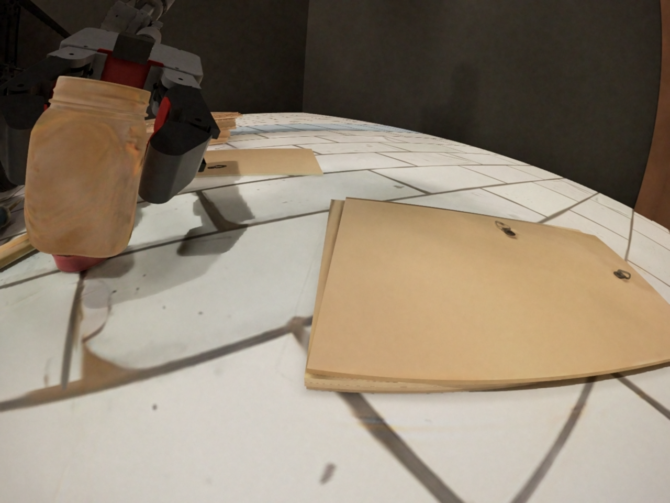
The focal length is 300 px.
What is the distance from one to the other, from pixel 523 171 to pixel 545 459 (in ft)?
2.733

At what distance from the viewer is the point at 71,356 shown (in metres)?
0.107

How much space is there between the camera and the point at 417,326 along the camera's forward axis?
138 millimetres

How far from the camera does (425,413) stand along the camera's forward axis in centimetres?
10.8

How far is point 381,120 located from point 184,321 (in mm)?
1528

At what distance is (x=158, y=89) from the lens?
24.1 cm

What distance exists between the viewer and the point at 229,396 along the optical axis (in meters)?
0.110

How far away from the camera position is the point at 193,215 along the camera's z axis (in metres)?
0.272

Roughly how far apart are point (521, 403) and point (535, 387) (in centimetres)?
1.5

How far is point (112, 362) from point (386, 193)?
0.332 meters

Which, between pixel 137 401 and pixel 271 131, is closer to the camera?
pixel 137 401

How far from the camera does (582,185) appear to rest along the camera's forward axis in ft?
2.363

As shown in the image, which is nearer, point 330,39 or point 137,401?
point 137,401

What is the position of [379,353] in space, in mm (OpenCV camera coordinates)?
(19, 44, 122)

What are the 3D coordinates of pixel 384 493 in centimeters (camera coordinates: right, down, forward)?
(1.7, 8.3, 7.8)

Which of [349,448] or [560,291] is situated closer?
[349,448]

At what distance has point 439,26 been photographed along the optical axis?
0.980 meters
